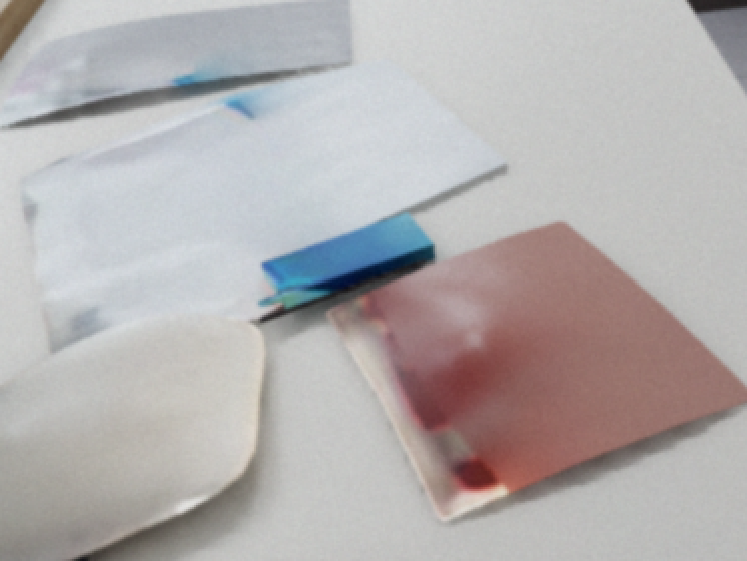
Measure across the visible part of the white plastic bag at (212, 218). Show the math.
Actual span ~ 21.0 cm
Edges: (38, 285), (462, 123)
Span in pixels = sqrt((462 - 38)**2 + (285 - 123)**2) = 454 px
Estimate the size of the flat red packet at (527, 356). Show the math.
Actual span ~ 10.3 cm
Edges: (386, 413), (662, 304)
Span in pixels = sqrt((662 - 386)**2 + (413 - 304)**2) = 297 px
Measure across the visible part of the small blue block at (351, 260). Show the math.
Actual span ~ 6.5 cm
Edges: (272, 289), (424, 234)
Span in pixels = sqrt((424 - 272)**2 + (289 - 234)**2) = 162 px
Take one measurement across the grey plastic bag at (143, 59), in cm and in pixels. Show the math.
Actual span ~ 21.6 cm
Edges: (12, 85), (349, 20)
Span in pixels = sqrt((349 - 12)**2 + (85 - 20)**2) = 343 px
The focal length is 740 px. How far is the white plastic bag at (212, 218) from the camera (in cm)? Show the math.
Depth = focal length * actual span / span in pixels = 740 * 21.0 / 454 = 34.2 cm
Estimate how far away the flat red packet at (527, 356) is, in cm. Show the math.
Depth = focal length * actual span / span in pixels = 740 * 10.3 / 297 = 25.7 cm
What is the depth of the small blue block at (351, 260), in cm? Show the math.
Depth = focal length * actual span / span in pixels = 740 * 6.5 / 162 = 29.7 cm
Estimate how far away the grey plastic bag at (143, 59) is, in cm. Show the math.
Depth = focal length * actual span / span in pixels = 740 * 21.6 / 343 = 46.6 cm
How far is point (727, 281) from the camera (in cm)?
26.4
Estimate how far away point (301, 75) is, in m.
0.432
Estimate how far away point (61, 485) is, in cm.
22.1
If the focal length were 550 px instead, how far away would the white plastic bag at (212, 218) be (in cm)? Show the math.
Depth = focal length * actual span / span in pixels = 550 * 21.0 / 454 = 25.4 cm
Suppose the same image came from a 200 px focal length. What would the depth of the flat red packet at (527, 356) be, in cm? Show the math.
Depth = focal length * actual span / span in pixels = 200 * 10.3 / 297 = 6.9 cm
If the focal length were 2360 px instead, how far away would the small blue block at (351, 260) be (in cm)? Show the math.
Depth = focal length * actual span / span in pixels = 2360 * 6.5 / 162 = 94.7 cm
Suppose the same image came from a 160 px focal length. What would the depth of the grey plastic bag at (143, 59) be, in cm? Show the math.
Depth = focal length * actual span / span in pixels = 160 * 21.6 / 343 = 10.1 cm
